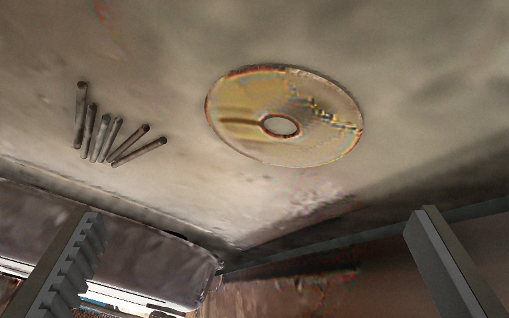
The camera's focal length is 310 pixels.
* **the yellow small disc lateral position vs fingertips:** right 0.9 inches
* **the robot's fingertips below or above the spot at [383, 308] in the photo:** above
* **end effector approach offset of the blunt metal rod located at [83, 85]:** 2.8 inches
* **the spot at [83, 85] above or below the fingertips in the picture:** above
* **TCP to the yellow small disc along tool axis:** 1.9 inches
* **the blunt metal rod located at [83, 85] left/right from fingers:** left 3.1 inches
